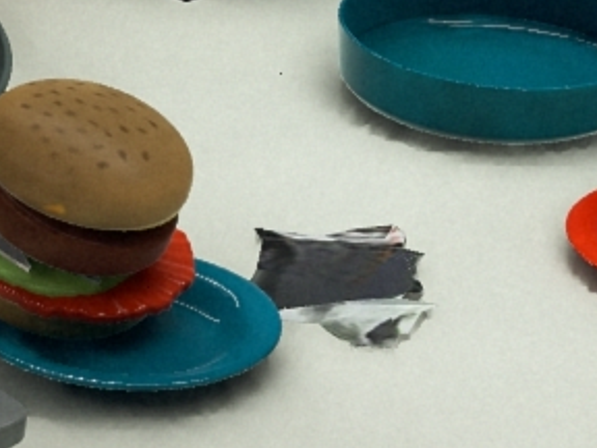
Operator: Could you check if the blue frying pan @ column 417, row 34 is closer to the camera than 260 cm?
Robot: yes
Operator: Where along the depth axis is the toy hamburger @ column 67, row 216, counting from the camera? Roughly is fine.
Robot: Roughly 128 cm from the viewpoint.
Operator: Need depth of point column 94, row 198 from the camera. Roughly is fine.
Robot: Roughly 127 cm from the viewpoint.
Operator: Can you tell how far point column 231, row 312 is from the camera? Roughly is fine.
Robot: Around 132 cm.
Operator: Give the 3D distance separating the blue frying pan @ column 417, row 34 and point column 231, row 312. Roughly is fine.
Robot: roughly 25 cm
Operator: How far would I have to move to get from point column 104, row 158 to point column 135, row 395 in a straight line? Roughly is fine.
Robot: Somewhere around 7 cm.
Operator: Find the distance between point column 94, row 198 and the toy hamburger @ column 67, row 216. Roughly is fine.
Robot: roughly 1 cm
